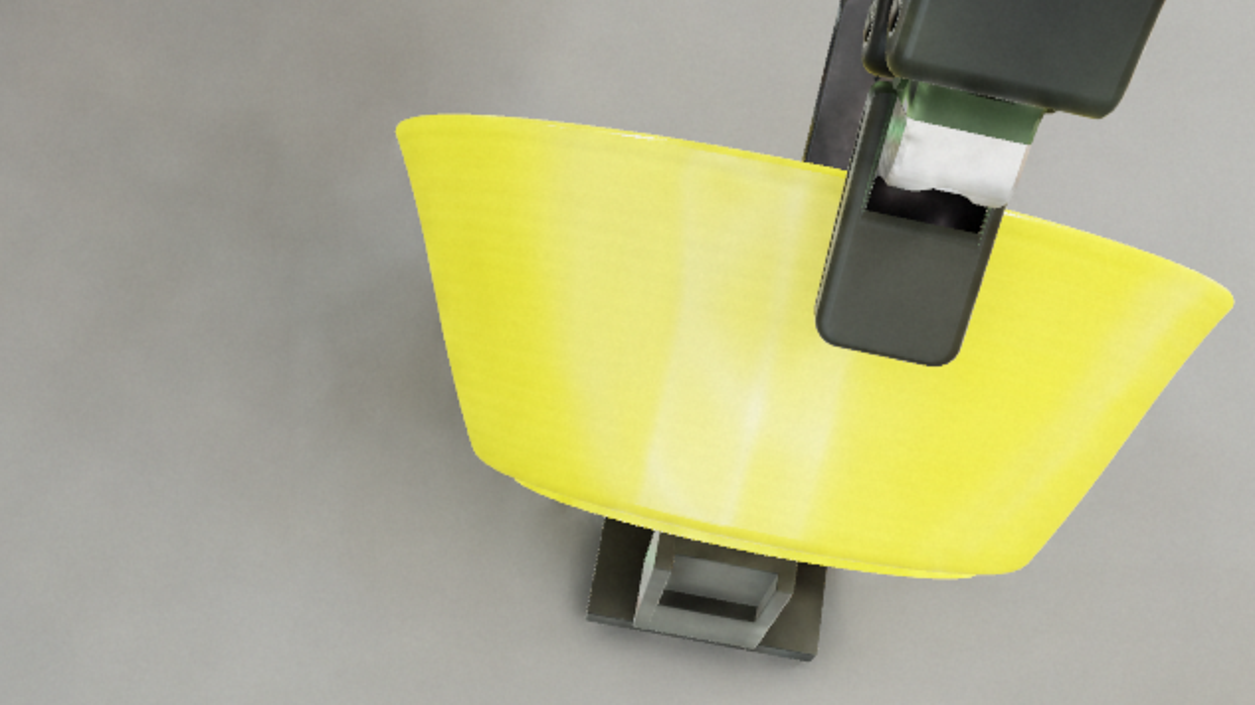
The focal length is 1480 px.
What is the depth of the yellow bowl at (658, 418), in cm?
28.2
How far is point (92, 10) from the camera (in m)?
0.407
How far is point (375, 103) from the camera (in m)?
0.411
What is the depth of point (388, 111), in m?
0.411
